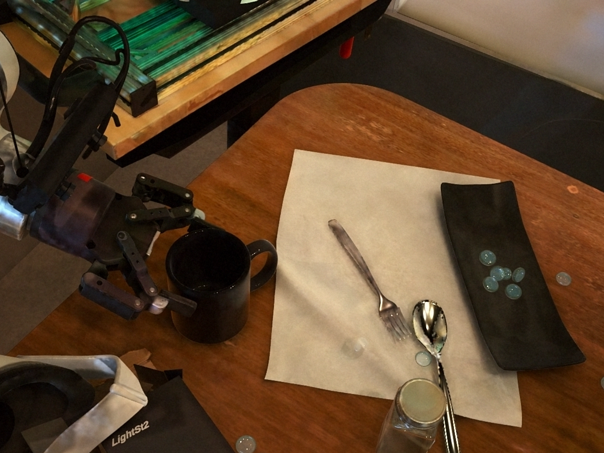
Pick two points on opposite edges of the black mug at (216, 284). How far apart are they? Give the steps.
Real span ≈ 12.1 cm
Edges: (203, 344), (228, 232)
Span in the image = sqrt((228 - 203)^2 + (344 - 232)^2) = 115 px
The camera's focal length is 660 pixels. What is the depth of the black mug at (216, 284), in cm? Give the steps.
Distance = focal length * real span / span in the image = 660 * 12.1 / 115 = 69.4 cm
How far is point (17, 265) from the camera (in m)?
1.628
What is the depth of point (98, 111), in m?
0.575
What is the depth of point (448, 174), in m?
0.884
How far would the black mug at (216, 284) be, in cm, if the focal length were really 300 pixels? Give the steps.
Distance = focal length * real span / span in the image = 300 * 12.1 / 115 = 31.6 cm
